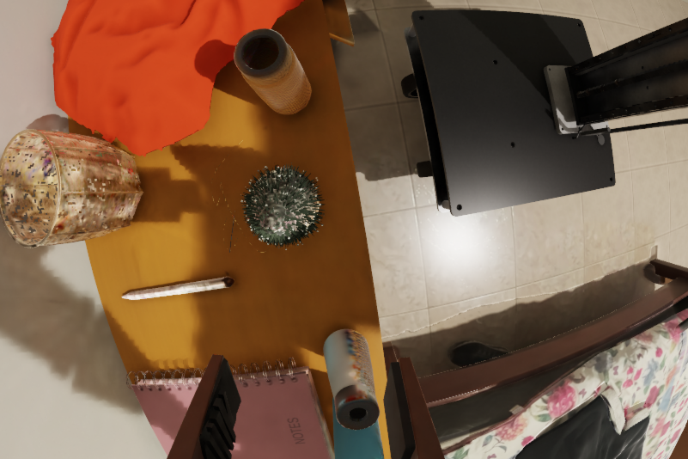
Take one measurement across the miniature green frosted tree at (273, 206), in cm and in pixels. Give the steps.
True size ≈ 5.5 cm
Edges: (242, 209), (318, 202)
Size in the image = √((318 − 242)² + (209 − 202)²) = 76 px
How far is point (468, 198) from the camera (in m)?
0.669
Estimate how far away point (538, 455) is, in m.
0.608
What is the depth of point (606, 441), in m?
0.597
